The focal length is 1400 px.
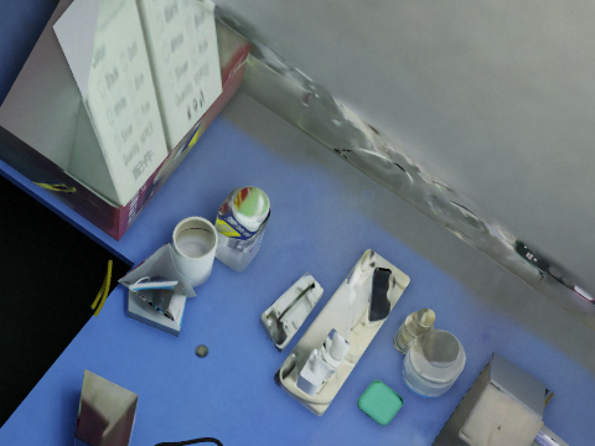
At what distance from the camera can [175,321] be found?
1764mm

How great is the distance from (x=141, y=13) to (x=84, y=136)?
19.4 centimetres

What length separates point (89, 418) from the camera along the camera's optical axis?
5.318ft

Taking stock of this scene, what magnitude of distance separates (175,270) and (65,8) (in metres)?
0.377

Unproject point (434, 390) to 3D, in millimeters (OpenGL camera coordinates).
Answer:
(173, -212, -1766)

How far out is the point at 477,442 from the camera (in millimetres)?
1597

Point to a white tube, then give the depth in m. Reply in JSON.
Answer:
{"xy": [189, 248], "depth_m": 1.813}

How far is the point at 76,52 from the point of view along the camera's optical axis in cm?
179.2

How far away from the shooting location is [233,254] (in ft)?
5.842

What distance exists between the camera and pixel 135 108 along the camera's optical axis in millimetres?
1771

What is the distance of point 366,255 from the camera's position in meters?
1.834

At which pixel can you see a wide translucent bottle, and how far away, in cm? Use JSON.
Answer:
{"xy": [413, 363], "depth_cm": 173.7}

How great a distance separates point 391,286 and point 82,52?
19.60 inches

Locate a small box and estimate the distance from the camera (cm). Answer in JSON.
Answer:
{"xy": [97, 409], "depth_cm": 162.6}

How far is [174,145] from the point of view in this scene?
5.767ft

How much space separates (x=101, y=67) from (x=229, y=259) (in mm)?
297

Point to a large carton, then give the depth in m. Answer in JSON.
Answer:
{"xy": [119, 122], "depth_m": 1.761}

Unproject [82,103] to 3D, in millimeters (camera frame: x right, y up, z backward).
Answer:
(-274, 152, -1771)
